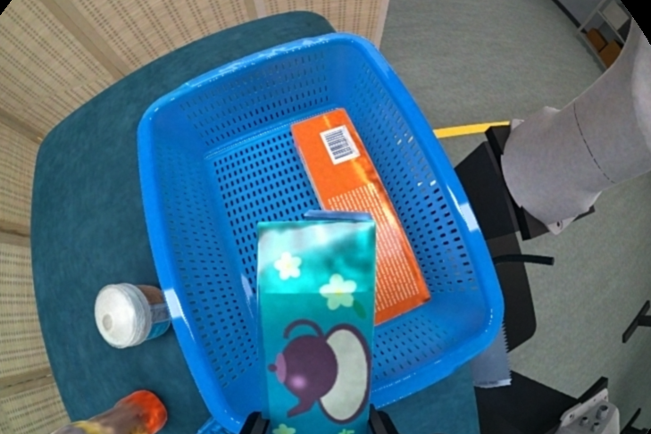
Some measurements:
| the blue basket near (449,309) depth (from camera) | 0.238 m |
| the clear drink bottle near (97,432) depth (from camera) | 0.152 m |
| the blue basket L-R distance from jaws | 0.133 m right |
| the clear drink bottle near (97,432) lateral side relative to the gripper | left |
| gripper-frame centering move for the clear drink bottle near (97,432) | 0.225 m left, 0.092 m down |
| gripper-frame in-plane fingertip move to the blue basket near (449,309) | 0.133 m right, 0.047 m up |
